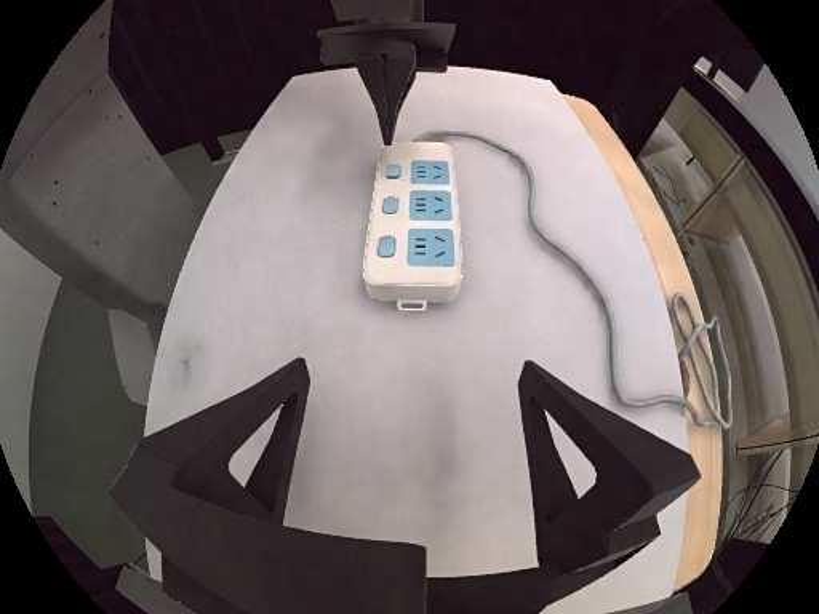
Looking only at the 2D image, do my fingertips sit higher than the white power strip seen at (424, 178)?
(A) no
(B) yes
(A) no

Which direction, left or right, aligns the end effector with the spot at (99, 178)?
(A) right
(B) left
(B) left

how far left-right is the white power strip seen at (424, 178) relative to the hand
6mm right.

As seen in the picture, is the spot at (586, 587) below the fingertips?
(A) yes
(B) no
(A) yes

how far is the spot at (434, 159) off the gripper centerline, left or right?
15mm right.

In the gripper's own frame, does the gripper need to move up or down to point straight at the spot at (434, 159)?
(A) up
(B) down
(A) up

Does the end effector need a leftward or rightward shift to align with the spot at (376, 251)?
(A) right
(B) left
(B) left

